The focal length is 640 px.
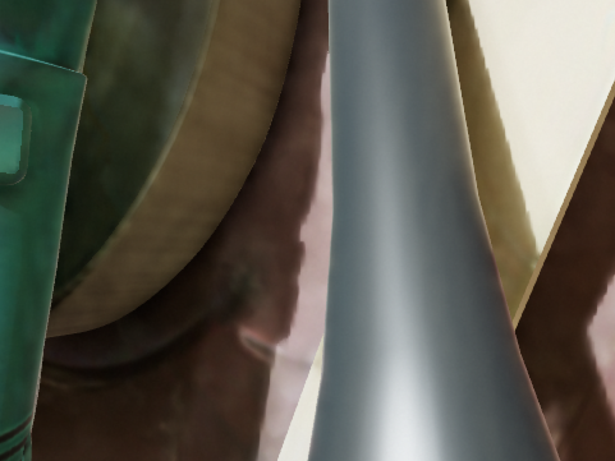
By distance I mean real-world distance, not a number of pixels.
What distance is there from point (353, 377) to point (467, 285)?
0.88 inches

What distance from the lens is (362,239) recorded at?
10.4 centimetres

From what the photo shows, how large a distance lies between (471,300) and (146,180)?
0.138 metres

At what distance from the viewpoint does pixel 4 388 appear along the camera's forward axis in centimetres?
17.0

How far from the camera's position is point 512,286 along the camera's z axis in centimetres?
15.8

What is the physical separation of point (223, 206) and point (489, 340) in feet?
0.558

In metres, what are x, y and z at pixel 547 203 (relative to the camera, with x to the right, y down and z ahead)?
(0.061, -0.007, 0.153)

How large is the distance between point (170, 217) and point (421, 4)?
130 mm

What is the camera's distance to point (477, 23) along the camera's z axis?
0.522ft

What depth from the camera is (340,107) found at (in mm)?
121

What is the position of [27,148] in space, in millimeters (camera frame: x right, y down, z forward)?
(-61, -18, 161)

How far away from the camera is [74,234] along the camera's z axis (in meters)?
0.219

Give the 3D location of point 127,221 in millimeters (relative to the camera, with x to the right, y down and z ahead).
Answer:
(-54, -2, 212)

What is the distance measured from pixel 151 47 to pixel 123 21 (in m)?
0.013

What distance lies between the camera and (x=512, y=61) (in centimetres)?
15.6

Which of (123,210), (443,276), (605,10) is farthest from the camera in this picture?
(123,210)

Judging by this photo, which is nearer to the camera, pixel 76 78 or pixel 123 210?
pixel 76 78

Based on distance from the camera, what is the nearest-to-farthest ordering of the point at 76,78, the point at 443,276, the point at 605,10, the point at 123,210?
the point at 443,276 < the point at 605,10 < the point at 76,78 < the point at 123,210

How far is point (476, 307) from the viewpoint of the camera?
0.095 metres

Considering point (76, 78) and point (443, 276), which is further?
point (76, 78)

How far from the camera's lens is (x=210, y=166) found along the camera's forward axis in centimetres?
22.9

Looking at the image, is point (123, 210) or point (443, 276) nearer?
point (443, 276)

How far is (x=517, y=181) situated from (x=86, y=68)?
0.141 m
